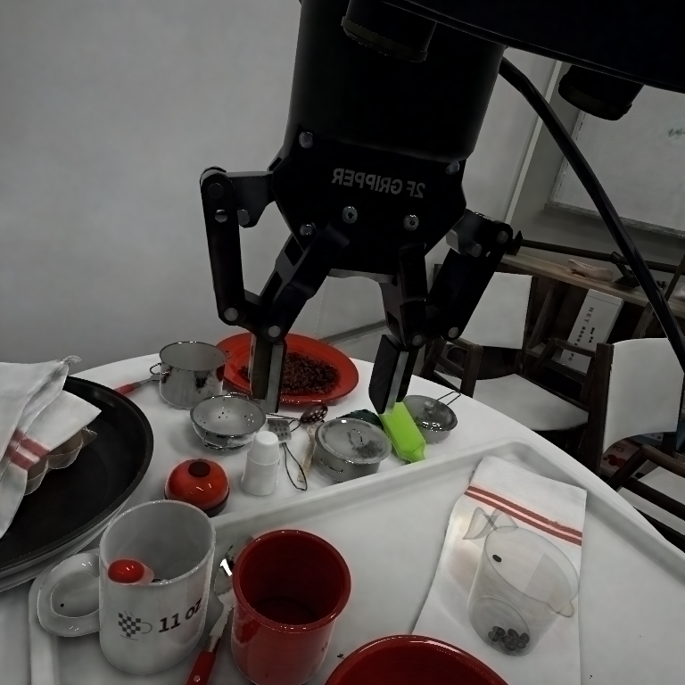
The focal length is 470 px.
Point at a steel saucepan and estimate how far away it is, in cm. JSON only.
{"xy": [197, 373], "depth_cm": 65.5}
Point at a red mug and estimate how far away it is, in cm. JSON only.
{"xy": [272, 634], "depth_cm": 33.3}
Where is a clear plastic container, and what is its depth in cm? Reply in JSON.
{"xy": [542, 581], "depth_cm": 44.7}
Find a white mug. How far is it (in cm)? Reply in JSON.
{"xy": [164, 608], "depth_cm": 32.9}
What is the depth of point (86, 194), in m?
0.748
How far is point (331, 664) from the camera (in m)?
0.387
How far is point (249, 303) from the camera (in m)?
0.198
